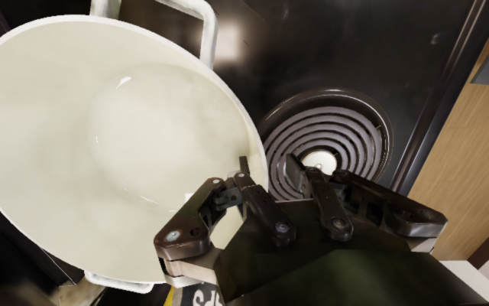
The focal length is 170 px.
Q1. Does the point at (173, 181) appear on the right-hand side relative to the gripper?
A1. no

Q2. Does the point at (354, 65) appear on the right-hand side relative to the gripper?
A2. yes

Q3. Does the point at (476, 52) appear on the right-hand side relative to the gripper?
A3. yes

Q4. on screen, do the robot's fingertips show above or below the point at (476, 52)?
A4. below

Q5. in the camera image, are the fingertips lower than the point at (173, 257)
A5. no

